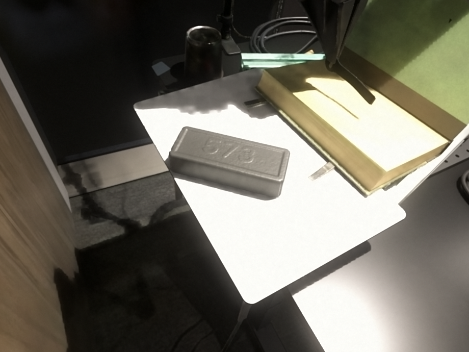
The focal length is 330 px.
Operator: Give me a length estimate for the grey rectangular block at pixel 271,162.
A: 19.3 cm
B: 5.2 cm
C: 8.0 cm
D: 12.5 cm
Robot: D: 12.5 cm
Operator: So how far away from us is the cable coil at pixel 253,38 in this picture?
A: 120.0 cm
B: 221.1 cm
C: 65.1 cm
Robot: C: 65.1 cm
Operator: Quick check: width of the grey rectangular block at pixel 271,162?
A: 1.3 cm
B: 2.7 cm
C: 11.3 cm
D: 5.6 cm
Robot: D: 5.6 cm
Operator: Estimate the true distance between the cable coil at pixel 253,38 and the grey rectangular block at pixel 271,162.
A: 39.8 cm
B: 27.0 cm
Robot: A: 39.8 cm
